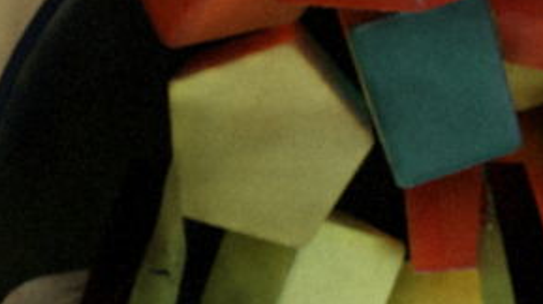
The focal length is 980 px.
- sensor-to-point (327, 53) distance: 22.7 cm
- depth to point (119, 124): 22.3 cm
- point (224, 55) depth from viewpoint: 19.6 cm
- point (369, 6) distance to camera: 15.5 cm
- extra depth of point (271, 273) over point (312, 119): 3.5 cm
